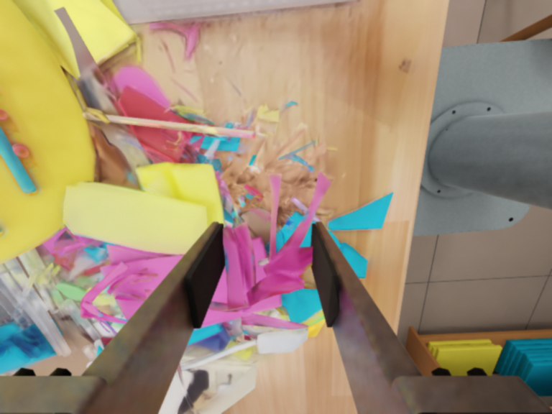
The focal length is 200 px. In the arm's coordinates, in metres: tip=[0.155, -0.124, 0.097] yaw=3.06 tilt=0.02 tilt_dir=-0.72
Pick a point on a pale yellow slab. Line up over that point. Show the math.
Pale yellow slab: at (88, 214)
Where the gripper would land: (271, 203)
Error right in the image ≈ -0.152 m
Error up in the image ≈ 0.006 m (measured in the arm's xy plane; from this camera angle, the point appears below the landing spot)
Image right, in the arm's axes = (cos(yaw), sin(yaw)) = (cos(3.06), sin(3.06)) = (-0.997, 0.082)
Image up, in the arm's axes = (-sin(yaw), cos(yaw)) = (-0.082, -0.997)
Move = error right × image right + error up × image up = -0.152 × (-0.997, 0.082) + 0.006 × (-0.082, -0.997) = (0.151, -0.018) m
New position = tip + move = (0.155, -0.124) + (0.151, -0.018) = (0.306, -0.142) m
Distance to move = √(0.151² + (-0.018)²) = 0.152 m
Lined up to begin with (within 0.02 m)? 0.152 ≥ 0.02, so no
